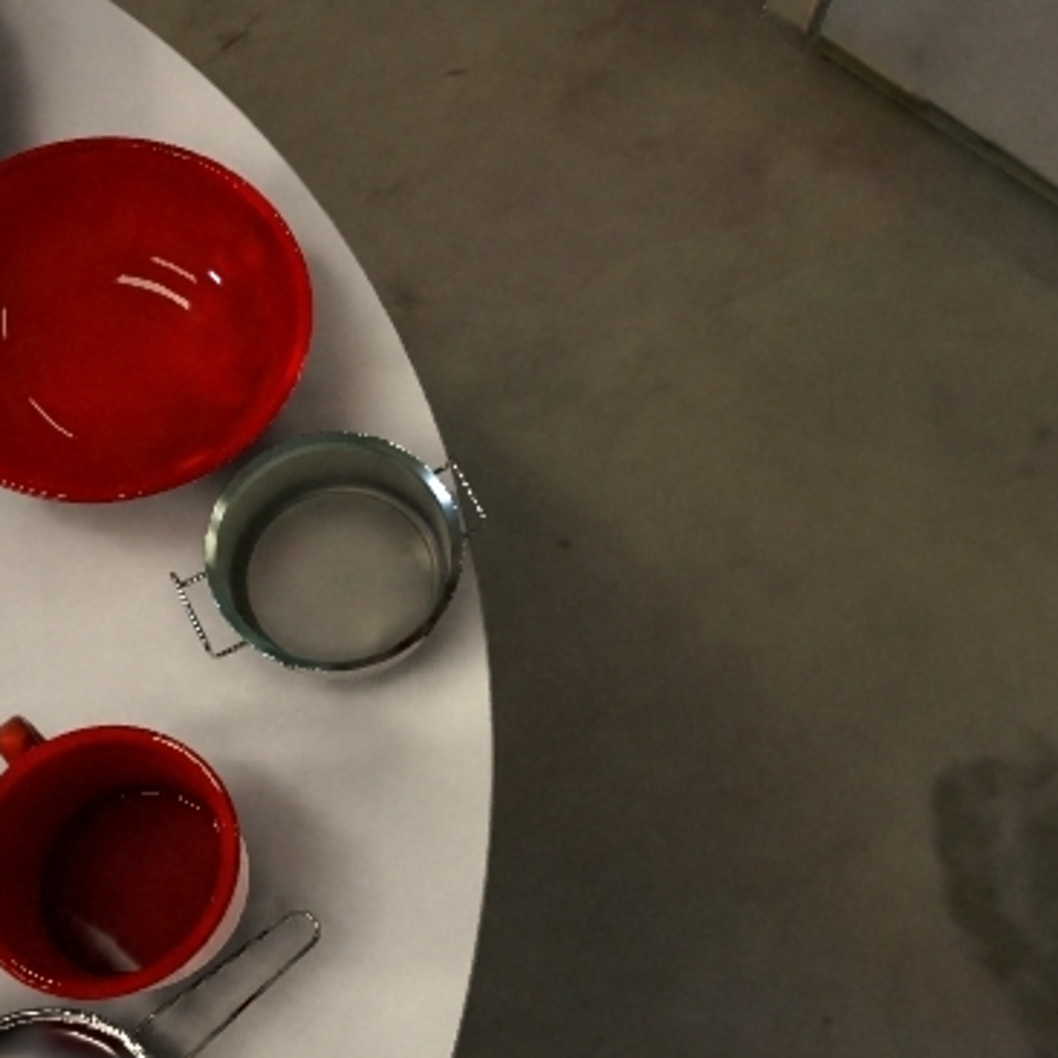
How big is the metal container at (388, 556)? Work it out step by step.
Physical span ≈ 10.1 cm
Opposite edges: (205, 530), (459, 579)
Apparent span = √((459 − 205)² + (579 − 530)²) = 259 px
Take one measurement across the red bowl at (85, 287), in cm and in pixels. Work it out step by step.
Physical span ≈ 15.5 cm
Opposite edges: (99, 136), (99, 502)
Apparent span = 502 − 136 = 366 px
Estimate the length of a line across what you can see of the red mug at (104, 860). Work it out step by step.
Physical span ≈ 8.9 cm
Opposite edges: (91, 999), (118, 725)
Apparent span = √((118 − 91)² + (999 − 725)²) = 275 px
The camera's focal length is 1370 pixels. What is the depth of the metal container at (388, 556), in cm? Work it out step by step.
Distance from the camera = focal length × physical span ÷ apparent span = 1370 × 10.1 ÷ 259 = 53.4 cm
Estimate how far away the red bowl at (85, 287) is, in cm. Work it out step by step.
Distance from the camera = focal length × physical span ÷ apparent span = 1370 × 15.5 ÷ 366 = 58.0 cm
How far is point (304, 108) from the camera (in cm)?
151.3
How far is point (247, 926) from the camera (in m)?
0.53
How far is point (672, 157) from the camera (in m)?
1.55
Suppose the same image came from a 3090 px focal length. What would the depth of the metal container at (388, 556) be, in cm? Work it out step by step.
Distance from the camera = focal length × physical span ÷ apparent span = 3090 × 10.1 ÷ 259 = 120.5 cm
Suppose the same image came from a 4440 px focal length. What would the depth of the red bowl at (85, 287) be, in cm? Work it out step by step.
Distance from the camera = focal length × physical span ÷ apparent span = 4440 × 15.5 ÷ 366 = 188.0 cm
